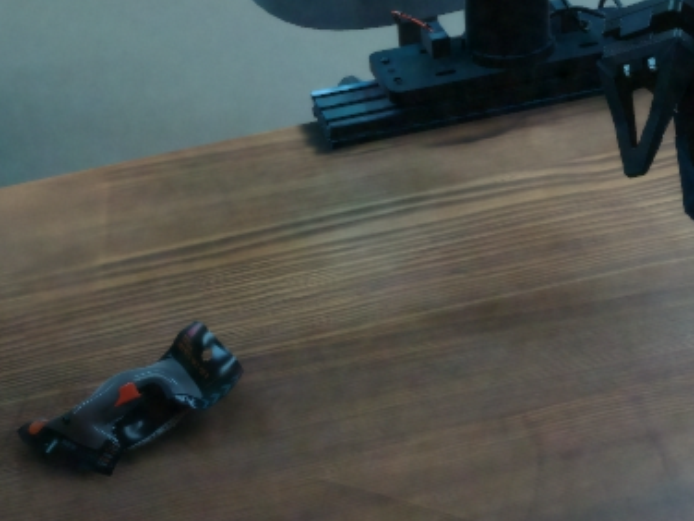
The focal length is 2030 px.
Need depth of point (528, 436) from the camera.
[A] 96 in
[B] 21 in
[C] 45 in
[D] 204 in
[C]
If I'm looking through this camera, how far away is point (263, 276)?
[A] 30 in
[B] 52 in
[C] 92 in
[B]
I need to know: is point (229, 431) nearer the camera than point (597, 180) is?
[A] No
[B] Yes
[B]
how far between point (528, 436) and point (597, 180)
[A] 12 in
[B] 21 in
[A]
